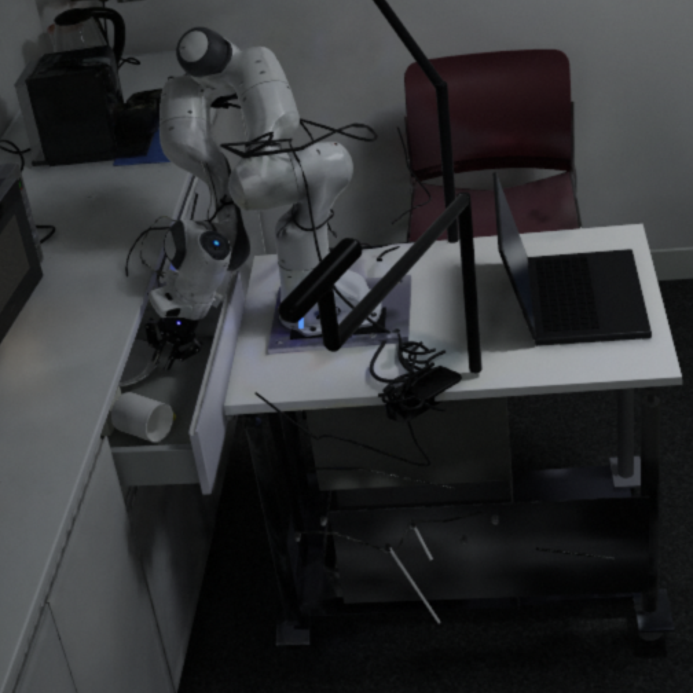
Tell which is farther away: the spot at pixel x=79, y=604 or the laptop at x=589, y=279. Answer in a sentence.

That's the laptop at x=589, y=279.

Tell me the distance from the viewpoint to the cabinet door at x=161, y=536. Tell me briefly.

Roughly 9.4 ft.

Distance of the spot at pixel x=165, y=576 from the lens? Tell me briefly.

Maybe 9.4 ft.

How much distance separates the camera from the spot at pixel x=222, y=638? Tell me briefly.

Roughly 10.5 ft from the viewpoint.

From the camera, how far is the spot at pixel x=623, y=255? Answer in a sentence.

That's 9.8 ft.

How far does the camera sit from the spot at pixel x=692, y=651? Tell me briefly.

9.9 ft from the camera.

